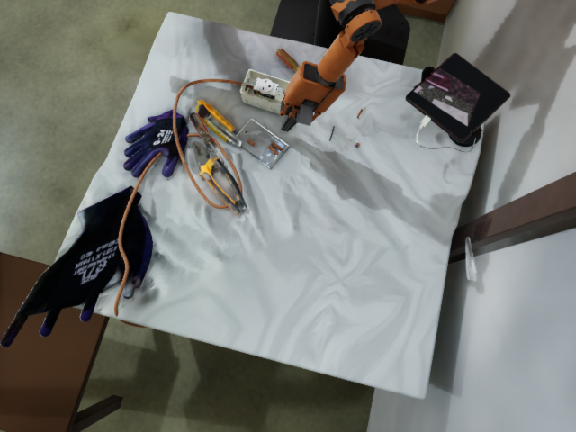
Estimate how far from the lens the spot at (481, 32) is.
Answer:
132.2 centimetres
distance from camera to the yellow utility knife at (218, 127)?
Answer:
91.8 centimetres
Find the depth of the metal plate at (267, 156).
Answer:
91.0 centimetres
